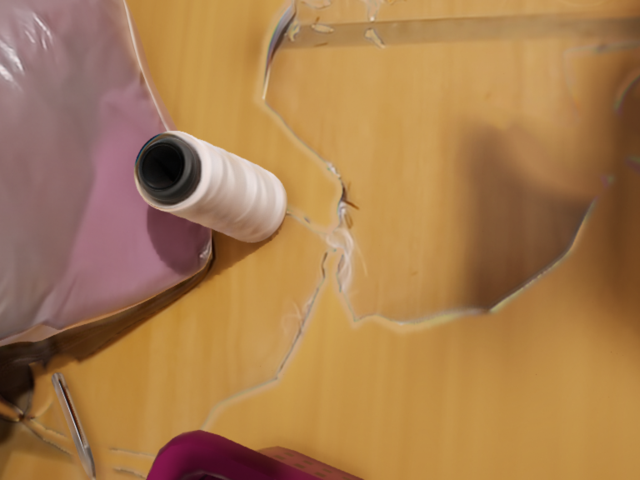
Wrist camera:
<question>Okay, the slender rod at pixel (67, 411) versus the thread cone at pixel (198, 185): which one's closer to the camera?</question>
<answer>the thread cone</answer>
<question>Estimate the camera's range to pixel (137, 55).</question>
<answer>roughly 31.3 centimeters</answer>
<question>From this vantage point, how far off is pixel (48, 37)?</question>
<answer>roughly 25.2 centimeters</answer>
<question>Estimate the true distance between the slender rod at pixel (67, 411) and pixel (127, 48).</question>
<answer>roughly 25.0 centimeters</answer>
